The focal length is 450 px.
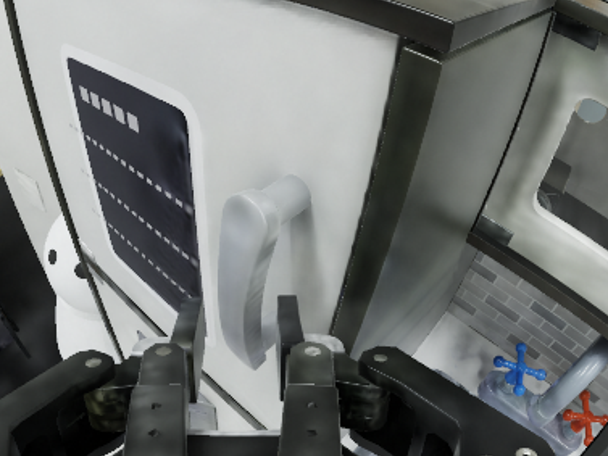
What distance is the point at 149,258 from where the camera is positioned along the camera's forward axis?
280 mm

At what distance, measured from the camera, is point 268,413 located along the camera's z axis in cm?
27.8

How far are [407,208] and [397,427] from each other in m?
0.06

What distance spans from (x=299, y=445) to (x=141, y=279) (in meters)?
0.27

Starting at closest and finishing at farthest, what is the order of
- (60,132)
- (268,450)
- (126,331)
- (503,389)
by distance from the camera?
1. (268,450)
2. (60,132)
3. (503,389)
4. (126,331)

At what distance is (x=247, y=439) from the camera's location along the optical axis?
0.08 metres

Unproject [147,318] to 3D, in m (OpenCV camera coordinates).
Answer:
(-0.130, 0.075, 0.352)

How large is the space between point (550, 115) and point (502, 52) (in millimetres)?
110

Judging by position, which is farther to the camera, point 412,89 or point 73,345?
point 73,345

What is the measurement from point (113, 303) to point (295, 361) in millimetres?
366

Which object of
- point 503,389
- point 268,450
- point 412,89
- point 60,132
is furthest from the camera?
point 503,389

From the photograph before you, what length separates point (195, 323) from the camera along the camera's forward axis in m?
0.14

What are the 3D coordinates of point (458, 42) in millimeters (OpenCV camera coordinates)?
(37, -43, 94)

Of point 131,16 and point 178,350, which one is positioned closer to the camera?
point 178,350

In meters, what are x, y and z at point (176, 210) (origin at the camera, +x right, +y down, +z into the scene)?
(-0.064, -0.009, 0.219)

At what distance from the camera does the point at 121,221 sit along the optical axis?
0.924ft

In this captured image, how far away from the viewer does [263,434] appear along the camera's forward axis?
8.7 centimetres

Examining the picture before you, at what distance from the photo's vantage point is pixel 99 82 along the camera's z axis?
0.679 feet

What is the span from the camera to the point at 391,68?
106 millimetres

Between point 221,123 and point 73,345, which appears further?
point 73,345

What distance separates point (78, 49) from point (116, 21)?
52mm

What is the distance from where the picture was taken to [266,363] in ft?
0.78

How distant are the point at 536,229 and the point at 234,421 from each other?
27.2cm
